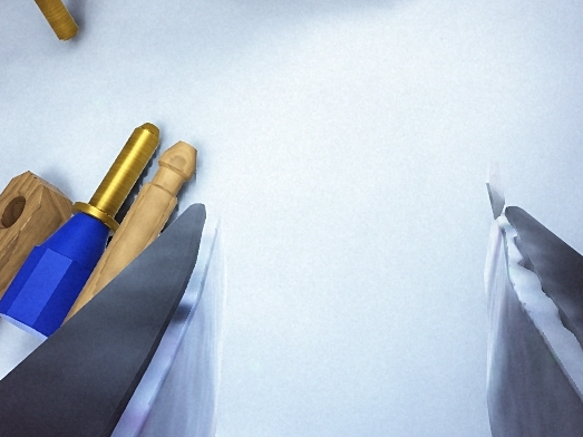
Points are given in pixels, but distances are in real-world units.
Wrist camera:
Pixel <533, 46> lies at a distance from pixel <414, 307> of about 2.5 inches.
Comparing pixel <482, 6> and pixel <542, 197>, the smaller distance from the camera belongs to pixel <542, 197>.
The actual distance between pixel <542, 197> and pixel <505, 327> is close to 4.0 inches.
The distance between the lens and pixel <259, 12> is 9.8 inches.
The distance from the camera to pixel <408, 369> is 6.6 inches.
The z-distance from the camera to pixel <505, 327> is 2.8 inches.
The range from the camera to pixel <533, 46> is 7.3 inches.
